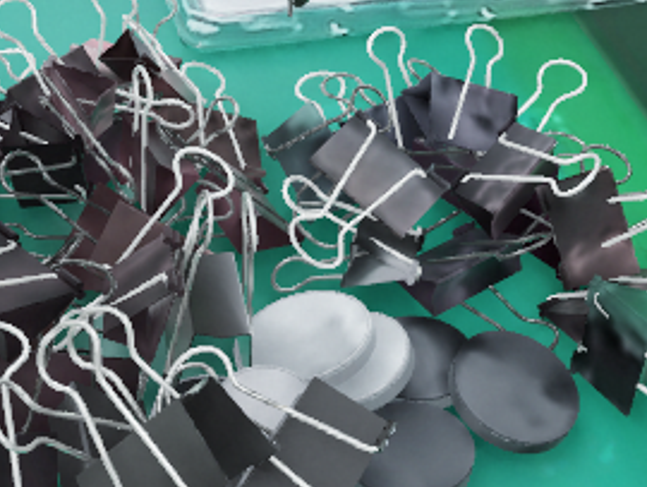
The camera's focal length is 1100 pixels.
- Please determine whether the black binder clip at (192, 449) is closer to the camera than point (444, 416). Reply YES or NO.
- YES
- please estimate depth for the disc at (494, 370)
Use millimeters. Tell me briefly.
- Estimated at 351 mm.
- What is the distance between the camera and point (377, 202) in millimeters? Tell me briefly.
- Depth: 374 mm.
